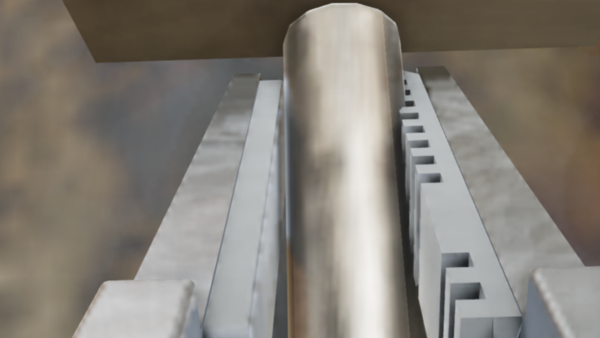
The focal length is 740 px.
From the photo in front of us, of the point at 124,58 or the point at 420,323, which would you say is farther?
the point at 124,58

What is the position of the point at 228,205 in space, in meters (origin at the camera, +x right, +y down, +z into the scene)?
(-0.006, 0.003, 0.063)

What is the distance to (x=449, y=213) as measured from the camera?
2.36 inches

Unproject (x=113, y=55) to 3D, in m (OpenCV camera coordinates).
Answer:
(-0.027, -0.017, 0.110)

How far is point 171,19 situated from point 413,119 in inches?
1.58

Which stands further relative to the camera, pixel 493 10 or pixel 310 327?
pixel 493 10

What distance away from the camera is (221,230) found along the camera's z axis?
0.059 meters

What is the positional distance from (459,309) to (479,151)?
26 mm

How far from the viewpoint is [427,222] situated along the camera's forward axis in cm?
6.2

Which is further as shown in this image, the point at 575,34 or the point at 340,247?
the point at 575,34

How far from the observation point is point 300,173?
0.079 meters

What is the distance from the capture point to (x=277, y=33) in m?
0.105

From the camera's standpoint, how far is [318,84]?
8.2 cm

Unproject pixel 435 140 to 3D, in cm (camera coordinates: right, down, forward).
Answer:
(1.4, -0.3, 7.4)

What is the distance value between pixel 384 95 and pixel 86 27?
4.6cm

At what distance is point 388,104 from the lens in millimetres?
81

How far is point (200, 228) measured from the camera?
0.059m

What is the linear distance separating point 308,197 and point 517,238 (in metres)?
0.027

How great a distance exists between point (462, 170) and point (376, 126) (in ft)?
0.048

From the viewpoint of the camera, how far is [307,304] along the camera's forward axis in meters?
0.073
